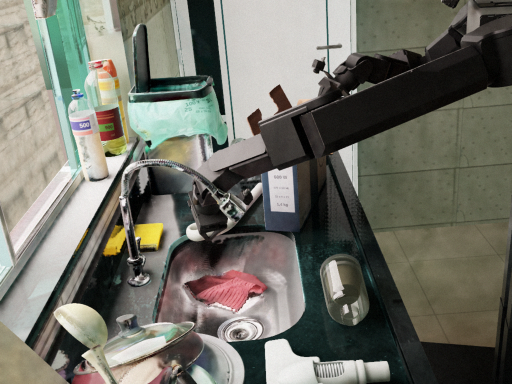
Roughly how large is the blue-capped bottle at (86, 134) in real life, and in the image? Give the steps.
Real size ≈ 20.2 cm
Edges: (78, 99), (98, 180)
Apparent size = √((98 − 78)² + (180 − 99)²) = 83 px
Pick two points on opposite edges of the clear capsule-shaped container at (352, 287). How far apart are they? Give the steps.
Real size ≈ 7.8 cm
Edges: (324, 294), (365, 285)
Apparent size = √((365 − 324)² + (294 − 285)²) = 42 px
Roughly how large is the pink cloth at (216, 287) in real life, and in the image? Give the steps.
Real size ≈ 18.7 cm
Edges: (186, 282), (260, 295)
Apparent size = √((260 − 186)² + (295 − 282)²) = 75 px
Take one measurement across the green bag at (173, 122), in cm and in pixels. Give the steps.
Real size ≈ 25.2 cm
Edges: (133, 129), (220, 115)
Apparent size = √((220 − 133)² + (129 − 115)²) = 88 px
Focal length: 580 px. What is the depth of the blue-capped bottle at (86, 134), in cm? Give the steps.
Distance = focal length × real size / apparent size = 580 × 20.2 / 83 = 141.2 cm
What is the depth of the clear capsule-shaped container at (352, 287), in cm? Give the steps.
Distance = focal length × real size / apparent size = 580 × 7.8 / 42 = 107.7 cm
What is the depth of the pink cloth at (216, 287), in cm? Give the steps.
Distance = focal length × real size / apparent size = 580 × 18.7 / 75 = 144.6 cm
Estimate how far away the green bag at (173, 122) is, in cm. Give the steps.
Distance = focal length × real size / apparent size = 580 × 25.2 / 88 = 166.1 cm
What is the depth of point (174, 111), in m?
1.57
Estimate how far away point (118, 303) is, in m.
1.20
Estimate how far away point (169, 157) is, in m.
1.65
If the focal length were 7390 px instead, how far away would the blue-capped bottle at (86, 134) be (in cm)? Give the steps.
Distance = focal length × real size / apparent size = 7390 × 20.2 / 83 = 1798.5 cm
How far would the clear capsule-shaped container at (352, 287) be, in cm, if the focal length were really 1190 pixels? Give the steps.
Distance = focal length × real size / apparent size = 1190 × 7.8 / 42 = 221.0 cm
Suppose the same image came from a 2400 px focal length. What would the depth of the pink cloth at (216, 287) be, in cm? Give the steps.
Distance = focal length × real size / apparent size = 2400 × 18.7 / 75 = 598.4 cm
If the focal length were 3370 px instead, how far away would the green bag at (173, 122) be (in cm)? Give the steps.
Distance = focal length × real size / apparent size = 3370 × 25.2 / 88 = 965.0 cm
